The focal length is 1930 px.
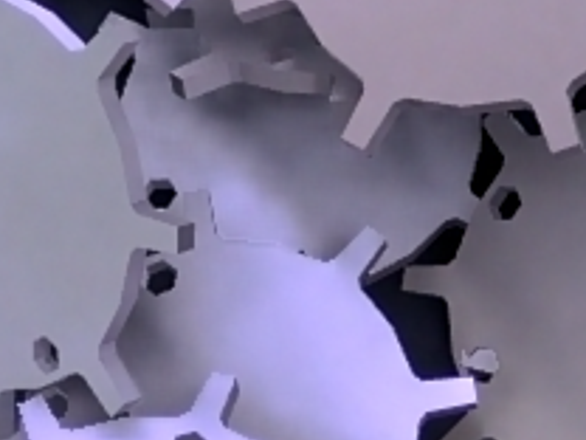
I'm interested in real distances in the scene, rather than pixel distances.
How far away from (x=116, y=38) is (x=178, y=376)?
1.29 inches

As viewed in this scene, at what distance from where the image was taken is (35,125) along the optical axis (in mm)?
160

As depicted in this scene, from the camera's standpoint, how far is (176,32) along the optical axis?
0.187 meters

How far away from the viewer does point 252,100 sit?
184 mm

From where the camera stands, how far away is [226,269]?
172 millimetres

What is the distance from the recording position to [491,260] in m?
0.173

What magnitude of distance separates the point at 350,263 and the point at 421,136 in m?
0.017

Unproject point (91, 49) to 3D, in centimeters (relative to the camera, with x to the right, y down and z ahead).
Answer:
(-1.6, -1.4, 15.4)

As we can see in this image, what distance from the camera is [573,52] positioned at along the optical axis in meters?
0.148

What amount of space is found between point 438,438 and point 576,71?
40 mm

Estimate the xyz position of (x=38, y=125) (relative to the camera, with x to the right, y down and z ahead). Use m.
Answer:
(-0.021, -0.008, 0.160)

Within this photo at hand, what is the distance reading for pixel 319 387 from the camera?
167mm

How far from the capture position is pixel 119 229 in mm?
156

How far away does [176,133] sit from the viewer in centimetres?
18.3

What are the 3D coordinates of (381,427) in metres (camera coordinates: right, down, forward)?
(0.008, 0.018, 0.165)
